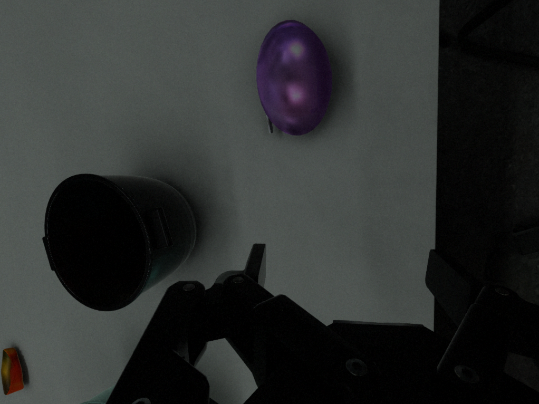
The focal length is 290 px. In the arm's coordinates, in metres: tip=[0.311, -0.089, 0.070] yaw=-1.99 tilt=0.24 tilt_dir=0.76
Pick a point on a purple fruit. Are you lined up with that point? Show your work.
Purple fruit: at (294, 98)
Going straight down, the gripper lands at: (351, 215)
Gap right in the image ~ -0.041 m
Gap up in the image ~ 0.094 m
Image right, in the arm's axes = (cos(yaw), sin(yaw)) = (cos(-1.99), sin(-1.99)) = (-0.407, -0.913)
Image up, in the arm's axes = (-sin(yaw), cos(yaw)) = (0.913, -0.407)
Move = gap right * image right + gap up * image up = -0.041 * (-0.407, -0.913) + 0.094 * (0.913, -0.407) = (0.103, -0.001) m
New position = tip + move = (0.311, -0.089) + (0.103, -0.001) = (0.414, -0.090) m
Distance to move = sqrt(0.103**2 + (-0.001)**2) = 0.103 m
Lined up (within 0.02 m)? 0.103 >= 0.02, so no
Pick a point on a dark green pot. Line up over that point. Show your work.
Dark green pot: at (115, 265)
Going straight down, the gripper lands at: (351, 215)
Gap right in the image ~ -0.238 m
Gap up in the image ~ -0.066 m
Image right, in the arm's axes = (cos(yaw), sin(yaw)) = (cos(-1.99), sin(-1.99)) = (-0.407, -0.913)
Image up, in the arm's axes = (-sin(yaw), cos(yaw)) = (0.913, -0.407)
Move = gap right * image right + gap up * image up = -0.238 * (-0.407, -0.913) + (-0.066) * (0.913, -0.407) = (0.037, 0.244) m
New position = tip + move = (0.311, -0.089) + (0.037, 0.244) = (0.348, 0.155) m
Distance to move = sqrt(0.037**2 + 0.244**2) = 0.247 m
Lined up to begin with (within 0.02 m)? 0.247 >= 0.02, so no
